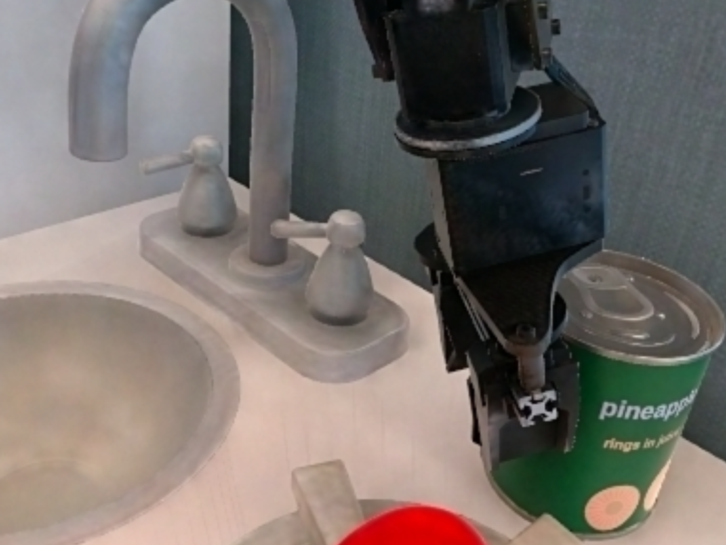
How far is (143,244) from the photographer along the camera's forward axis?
0.40m

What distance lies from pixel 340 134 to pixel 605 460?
0.858 ft

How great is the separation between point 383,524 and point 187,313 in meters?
0.20

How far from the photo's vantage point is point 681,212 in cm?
30.9

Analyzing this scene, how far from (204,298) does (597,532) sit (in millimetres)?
204

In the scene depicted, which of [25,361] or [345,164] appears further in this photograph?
[345,164]

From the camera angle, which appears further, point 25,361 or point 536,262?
point 25,361

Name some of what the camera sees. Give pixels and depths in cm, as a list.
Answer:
- spout (98,56): 26.4 cm
- tap handle (343,288): 33.5 cm

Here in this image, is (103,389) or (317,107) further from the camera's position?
(317,107)

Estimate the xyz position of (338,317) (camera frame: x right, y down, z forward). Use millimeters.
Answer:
(-11, 19, 340)

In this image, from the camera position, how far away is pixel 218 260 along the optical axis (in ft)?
1.26

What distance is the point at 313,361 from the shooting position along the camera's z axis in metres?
0.33

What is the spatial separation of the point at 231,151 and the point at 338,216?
234 millimetres

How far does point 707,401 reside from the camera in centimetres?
32.5

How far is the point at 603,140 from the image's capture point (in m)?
0.21

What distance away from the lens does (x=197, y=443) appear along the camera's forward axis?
29.5 centimetres

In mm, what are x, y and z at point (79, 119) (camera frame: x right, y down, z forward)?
(-96, -52, 272)

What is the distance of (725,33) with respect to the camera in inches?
10.90
